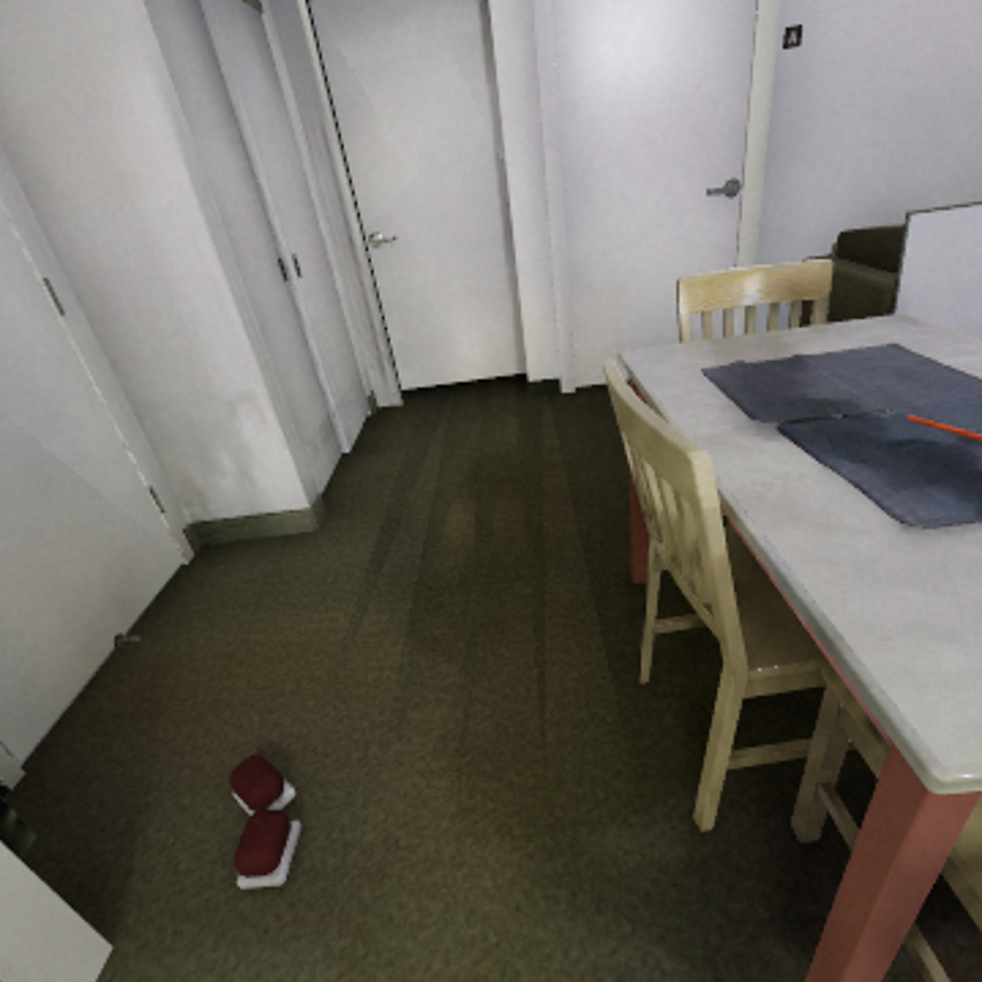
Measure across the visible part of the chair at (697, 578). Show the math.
Physical size ≈ 81.5 cm
Edges: (610, 360), (771, 763)
Size in the image = √((771 − 610)² + (763 − 360)²) = 434 px
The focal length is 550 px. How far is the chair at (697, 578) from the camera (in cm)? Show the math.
Depth = focal length × physical size ÷ size in the image = 550 × 81.5 ÷ 434 = 103.3 cm
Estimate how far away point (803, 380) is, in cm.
113.9
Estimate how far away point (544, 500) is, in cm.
230.3
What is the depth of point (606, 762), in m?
1.274
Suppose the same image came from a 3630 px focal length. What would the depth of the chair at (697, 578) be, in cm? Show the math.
Depth = focal length × physical size ÷ size in the image = 3630 × 81.5 ÷ 434 = 681.7 cm
